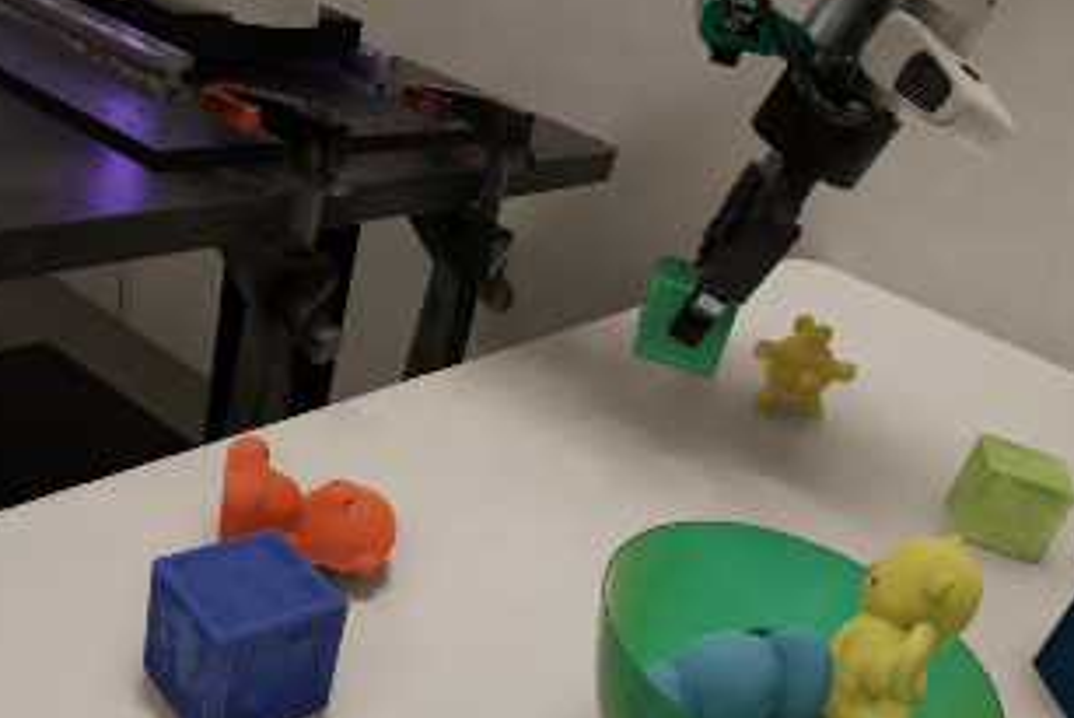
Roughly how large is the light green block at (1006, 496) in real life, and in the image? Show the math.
Real size ≈ 7.0 cm
Opposite edges: (959, 473), (1059, 523)
Apparent size = √((1059 - 959)² + (523 - 473)²) = 112 px
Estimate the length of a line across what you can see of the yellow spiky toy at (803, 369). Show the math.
Real size ≈ 6.2 cm
Opposite edges: (758, 402), (832, 350)
Apparent size = √((832 - 758)² + (402 - 350)²) = 90 px
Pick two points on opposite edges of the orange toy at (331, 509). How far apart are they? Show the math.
Real size ≈ 8.3 cm
Opposite edges: (224, 485), (398, 525)
Apparent size = √((398 - 224)² + (525 - 485)²) = 179 px
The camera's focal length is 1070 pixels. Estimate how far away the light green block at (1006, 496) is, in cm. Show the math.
Depth = focal length × real size / apparent size = 1070 × 7.0 / 112 = 66.9 cm
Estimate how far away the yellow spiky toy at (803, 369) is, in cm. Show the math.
Depth = focal length × real size / apparent size = 1070 × 6.2 / 90 = 73.7 cm
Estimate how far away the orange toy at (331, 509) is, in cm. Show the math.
Depth = focal length × real size / apparent size = 1070 × 8.3 / 179 = 49.6 cm
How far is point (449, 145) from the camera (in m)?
0.77
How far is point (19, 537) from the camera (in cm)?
46.7
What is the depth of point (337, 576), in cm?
49.8
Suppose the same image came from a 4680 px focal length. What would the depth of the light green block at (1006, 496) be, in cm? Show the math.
Depth = focal length × real size / apparent size = 4680 × 7.0 / 112 = 292.5 cm
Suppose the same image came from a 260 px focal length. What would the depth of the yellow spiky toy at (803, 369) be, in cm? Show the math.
Depth = focal length × real size / apparent size = 260 × 6.2 / 90 = 17.9 cm
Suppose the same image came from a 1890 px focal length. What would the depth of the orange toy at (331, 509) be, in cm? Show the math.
Depth = focal length × real size / apparent size = 1890 × 8.3 / 179 = 87.6 cm
